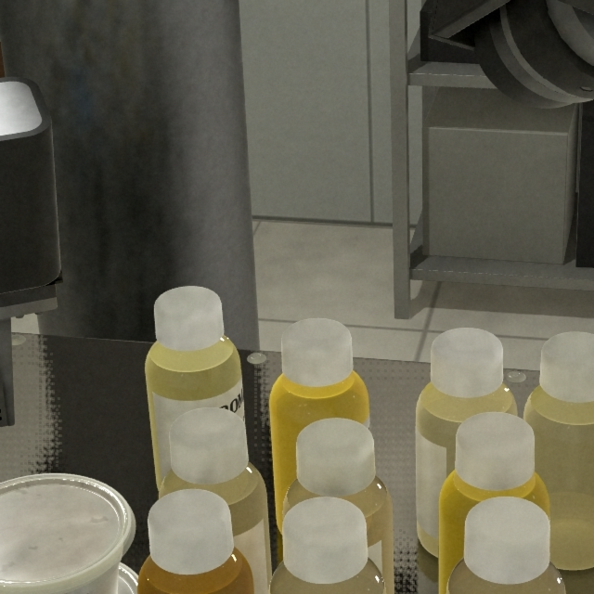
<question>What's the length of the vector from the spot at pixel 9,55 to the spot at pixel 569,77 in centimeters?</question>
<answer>47.7</answer>
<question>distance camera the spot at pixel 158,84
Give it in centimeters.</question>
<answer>105.3</answer>
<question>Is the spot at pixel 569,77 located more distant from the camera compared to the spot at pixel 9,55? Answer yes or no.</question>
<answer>no</answer>
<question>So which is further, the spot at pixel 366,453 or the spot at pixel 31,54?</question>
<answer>spot at pixel 31,54</answer>
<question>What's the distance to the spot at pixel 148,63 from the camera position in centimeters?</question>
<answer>104.4</answer>
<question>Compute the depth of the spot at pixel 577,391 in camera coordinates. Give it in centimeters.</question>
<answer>67.1</answer>
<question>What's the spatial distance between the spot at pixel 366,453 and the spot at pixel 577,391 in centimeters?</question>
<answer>10.2</answer>
